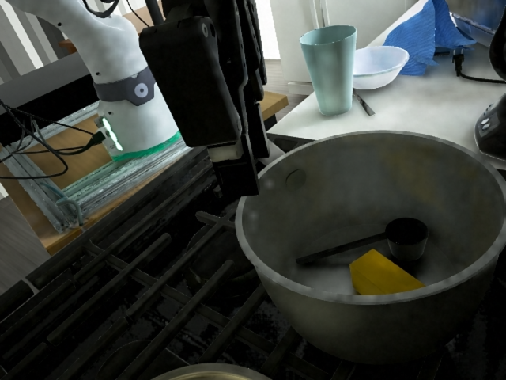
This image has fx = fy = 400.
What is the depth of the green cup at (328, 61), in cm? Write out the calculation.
Real size ≈ 14.7 cm
Edges: (328, 26), (328, 115)
Size in pixels = 115 − 26 = 89 px
Distance = focal length × real size / size in pixels = 400 × 14.7 / 89 = 66.1 cm
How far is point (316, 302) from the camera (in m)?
0.241
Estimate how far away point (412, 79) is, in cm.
72.8
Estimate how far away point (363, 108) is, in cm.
68.3
